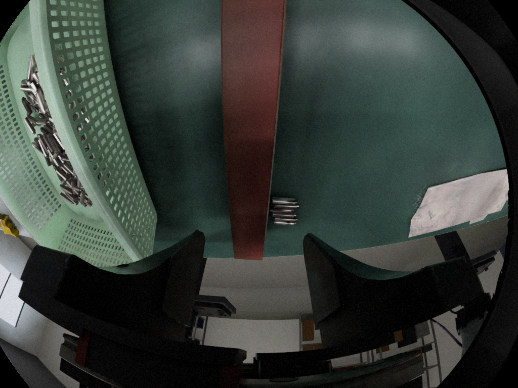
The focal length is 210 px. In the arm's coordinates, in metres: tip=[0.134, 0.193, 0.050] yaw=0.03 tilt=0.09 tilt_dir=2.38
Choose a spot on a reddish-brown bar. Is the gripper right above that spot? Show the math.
Reddish-brown bar: pixel (249, 45)
Going straight down, the gripper lands at: (253, 225)
Gap right in the picture ≈ -0.003 m
Gap up in the picture ≈ 0.113 m
Picture right, in the arm's axes = (cos(yaw), sin(yaw)) = (cos(0.03), sin(0.03)) = (1.000, 0.030)
Picture up, in the arm's axes = (-sin(yaw), cos(yaw)) = (-0.030, 1.000)
Move = gap right · picture right + gap up · picture up = -0.003 · (1.000, 0.030) + 0.113 · (-0.030, 1.000) = (-0.006, 0.113) m
Goal = tip + move = (0.134, 0.193) + (-0.006, 0.113) = (0.128, 0.306) m
Distance to move = √((-0.006)² + 0.113²) = 0.113 m
Lined up (within 0.02 m)? 0.113 ≥ 0.02, so no
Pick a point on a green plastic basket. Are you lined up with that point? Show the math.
Green plastic basket: pixel (114, 146)
Going straight down, the gripper lands at: (253, 225)
Gap right in the picture ≈ -0.093 m
Gap up in the picture ≈ 0.061 m
Picture right, in the arm's axes = (cos(yaw), sin(yaw)) = (cos(0.03), sin(0.03)) = (1.000, 0.030)
Picture up, in the arm's axes = (-sin(yaw), cos(yaw)) = (-0.030, 1.000)
Move = gap right · picture right + gap up · picture up = -0.093 · (1.000, 0.030) + 0.061 · (-0.030, 1.000) = (-0.095, 0.058) m
Goal = tip + move = (0.134, 0.193) + (-0.095, 0.058) = (0.039, 0.251) m
Distance to move = √((-0.095)² + 0.058²) = 0.111 m
Lined up (within 0.02 m)? 0.111 ≥ 0.02, so no
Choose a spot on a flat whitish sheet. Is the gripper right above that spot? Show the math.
Flat whitish sheet: pixel (468, 202)
Going straight down, the gripper lands at: (253, 225)
Gap right in the picture ≈ 0.255 m
Gap up in the picture ≈ 0.007 m
Picture right, in the arm's axes = (cos(yaw), sin(yaw)) = (cos(0.03), sin(0.03)) = (1.000, 0.030)
Picture up, in the arm's axes = (-sin(yaw), cos(yaw)) = (-0.030, 1.000)
Move = gap right · picture right + gap up · picture up = 0.255 · (1.000, 0.030) + 0.007 · (-0.030, 1.000) = (0.255, 0.015) m
Goal = tip + move = (0.134, 0.193) + (0.255, 0.015) = (0.389, 0.208) m
Distance to move = √(0.255² + 0.015²) = 0.255 m
Lined up (within 0.02 m)? 0.255 ≥ 0.02, so no
